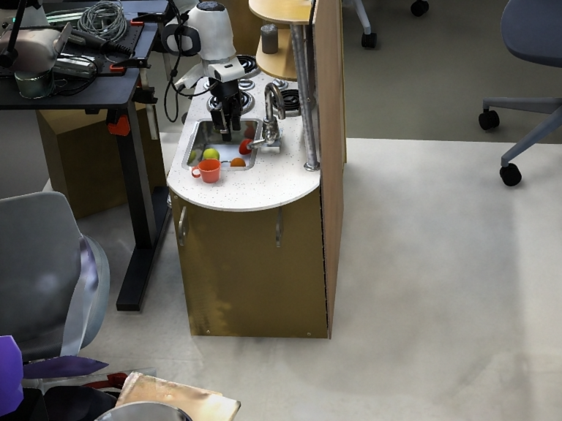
[request] Range to the coiled gray cable seen at <88, 10>? No need to be exact. Tell me briefly.
[reply] That's 3.3 metres.
[request] Range to the spot at <509, 315>? No need to be exact. Tell me briefly.
[reply] That's 3.3 metres.
[request] Range to the grey cylinder seen at <267, 41>? No need to be exact. Tell me briefly.
[reply] That's 2.9 metres.
